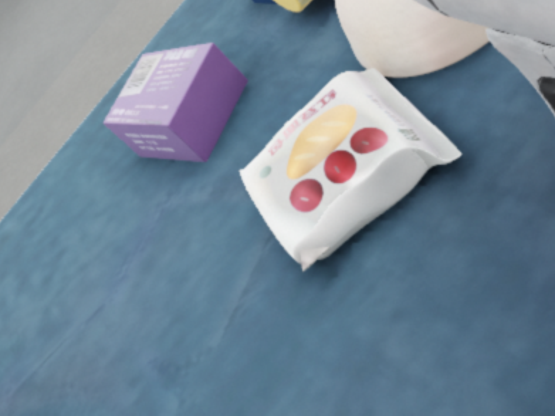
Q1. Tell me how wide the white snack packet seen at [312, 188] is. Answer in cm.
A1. 9.4

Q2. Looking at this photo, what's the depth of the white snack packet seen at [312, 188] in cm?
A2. 44.2

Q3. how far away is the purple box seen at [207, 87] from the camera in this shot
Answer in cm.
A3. 56.6

